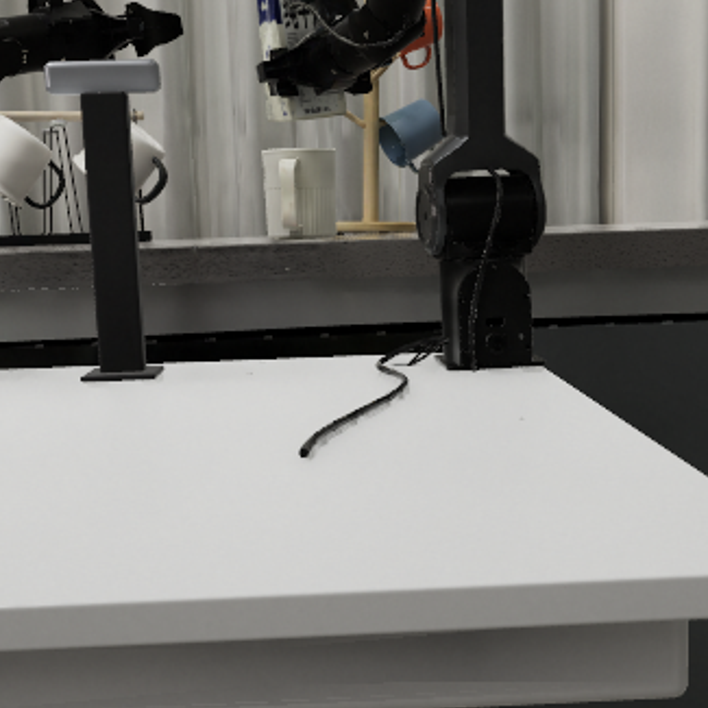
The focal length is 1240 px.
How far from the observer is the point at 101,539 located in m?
0.490

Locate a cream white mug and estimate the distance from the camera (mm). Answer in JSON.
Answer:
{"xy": [303, 203], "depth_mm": 1362}

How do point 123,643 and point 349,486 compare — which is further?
point 349,486

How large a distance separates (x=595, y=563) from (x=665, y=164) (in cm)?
159.3

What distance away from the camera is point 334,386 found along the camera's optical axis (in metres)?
0.919

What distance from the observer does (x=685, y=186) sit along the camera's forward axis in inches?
75.53

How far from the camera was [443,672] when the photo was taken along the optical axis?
0.447m

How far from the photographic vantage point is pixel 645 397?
1.291 m

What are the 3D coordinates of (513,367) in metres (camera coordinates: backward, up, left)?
(-0.987, -0.011, -0.127)

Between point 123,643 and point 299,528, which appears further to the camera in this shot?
point 299,528

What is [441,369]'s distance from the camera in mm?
1001

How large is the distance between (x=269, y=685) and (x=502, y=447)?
0.243m

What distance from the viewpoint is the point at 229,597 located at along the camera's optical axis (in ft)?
1.335

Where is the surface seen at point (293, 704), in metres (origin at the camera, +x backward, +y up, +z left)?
(-0.447, -0.129, 0.022)

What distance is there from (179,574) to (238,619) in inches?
1.49

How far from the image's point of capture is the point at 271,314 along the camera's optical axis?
4.175ft

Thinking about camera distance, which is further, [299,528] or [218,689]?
[299,528]

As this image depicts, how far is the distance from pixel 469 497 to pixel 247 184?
1453 millimetres
